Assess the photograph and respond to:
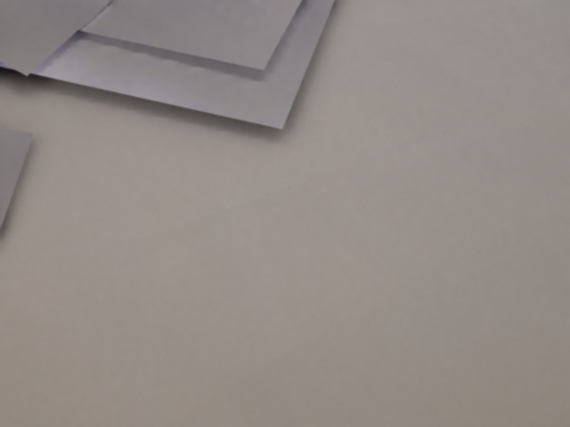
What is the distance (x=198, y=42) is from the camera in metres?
0.32

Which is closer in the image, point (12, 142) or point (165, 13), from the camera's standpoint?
point (12, 142)

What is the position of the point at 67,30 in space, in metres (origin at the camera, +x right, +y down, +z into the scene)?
(-0.060, -0.050, 0.320)

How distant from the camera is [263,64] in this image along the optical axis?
1.019 ft

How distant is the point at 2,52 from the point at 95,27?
0.086ft

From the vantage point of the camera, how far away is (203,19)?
322 millimetres

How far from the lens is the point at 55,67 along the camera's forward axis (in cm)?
31.6

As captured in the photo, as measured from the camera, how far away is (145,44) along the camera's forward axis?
1.040 ft

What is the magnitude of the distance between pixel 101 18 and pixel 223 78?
0.133 feet

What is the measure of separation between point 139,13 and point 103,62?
0.061 ft

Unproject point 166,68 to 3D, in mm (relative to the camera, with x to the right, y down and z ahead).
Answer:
(-32, -39, 314)

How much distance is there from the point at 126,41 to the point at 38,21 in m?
0.03

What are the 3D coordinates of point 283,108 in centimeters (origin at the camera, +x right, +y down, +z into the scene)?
(0.0, -2.7, 30.5)

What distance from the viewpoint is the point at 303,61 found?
0.32 meters

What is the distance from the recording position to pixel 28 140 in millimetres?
303

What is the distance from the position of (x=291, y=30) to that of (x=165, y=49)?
3.5cm

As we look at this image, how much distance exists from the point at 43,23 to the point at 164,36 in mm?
34

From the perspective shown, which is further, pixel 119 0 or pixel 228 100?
pixel 119 0

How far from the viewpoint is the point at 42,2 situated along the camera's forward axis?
0.33m

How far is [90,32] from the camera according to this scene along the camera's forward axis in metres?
0.32

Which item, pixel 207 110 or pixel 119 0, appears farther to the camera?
pixel 119 0
